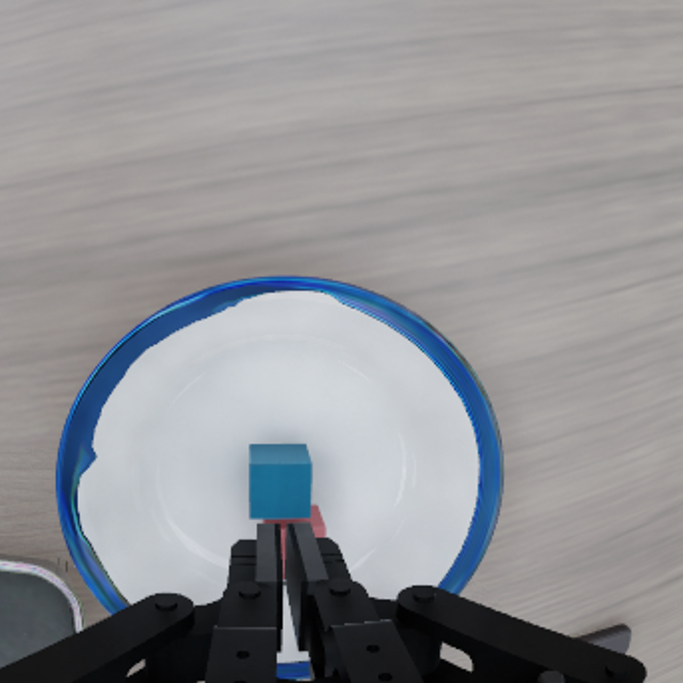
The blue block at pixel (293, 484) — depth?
around 0.203 m
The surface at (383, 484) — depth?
around 0.229 m
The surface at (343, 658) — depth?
around 0.106 m
